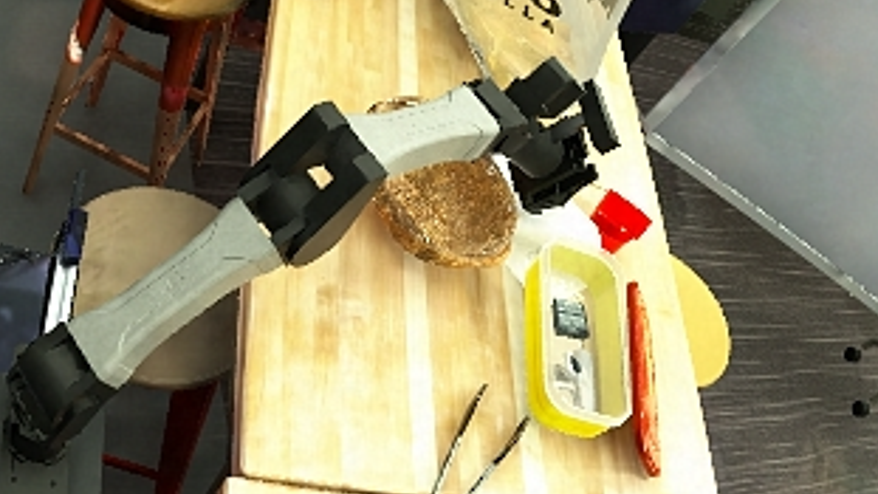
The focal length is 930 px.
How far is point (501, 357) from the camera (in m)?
1.067
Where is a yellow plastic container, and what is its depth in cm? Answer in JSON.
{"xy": [580, 269], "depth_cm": 116.0}
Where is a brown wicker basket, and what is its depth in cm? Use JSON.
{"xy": [447, 213], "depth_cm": 107.9}
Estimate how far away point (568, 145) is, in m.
1.084
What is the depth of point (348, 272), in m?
1.007
